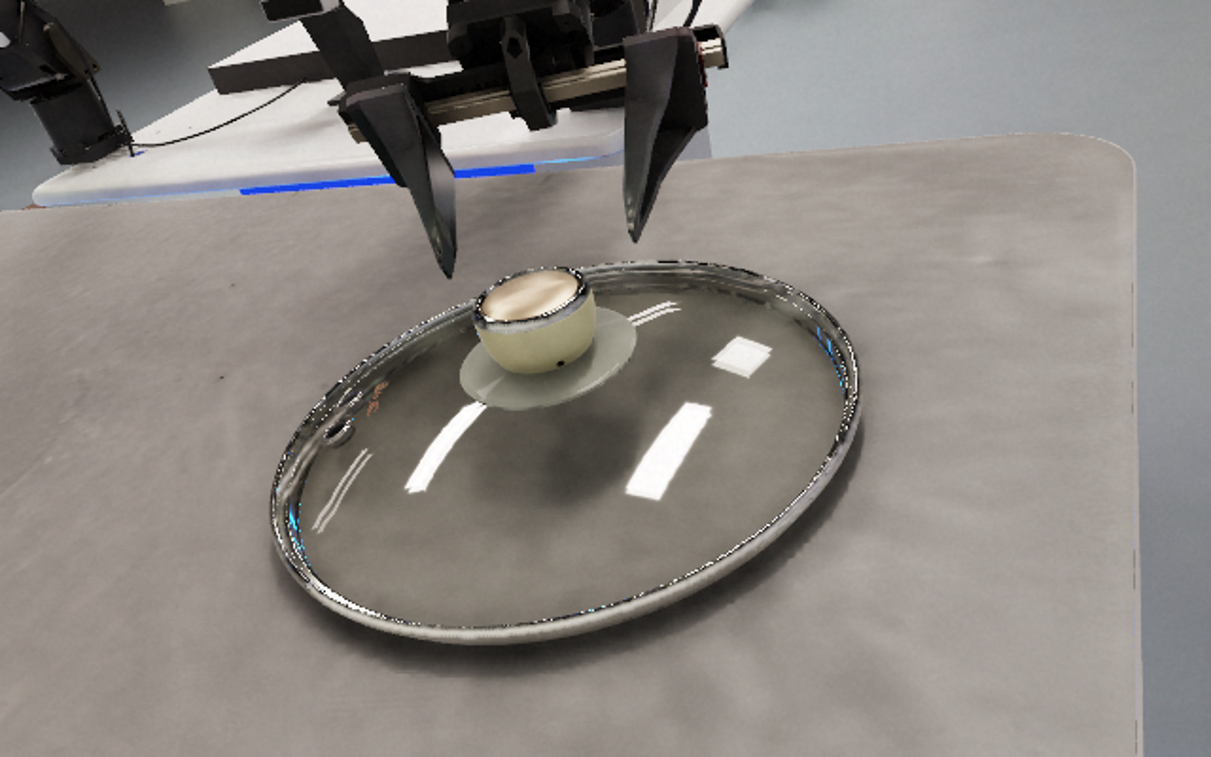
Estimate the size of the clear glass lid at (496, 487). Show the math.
Physical span: about 22.4 cm
Edge pixels: (301, 585), (835, 318)
Span in the image = sqrt((835 - 301)^2 + (585 - 318)^2) = 597 px
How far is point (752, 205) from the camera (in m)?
0.52
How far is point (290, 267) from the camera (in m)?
0.59
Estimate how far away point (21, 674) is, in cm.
32.6
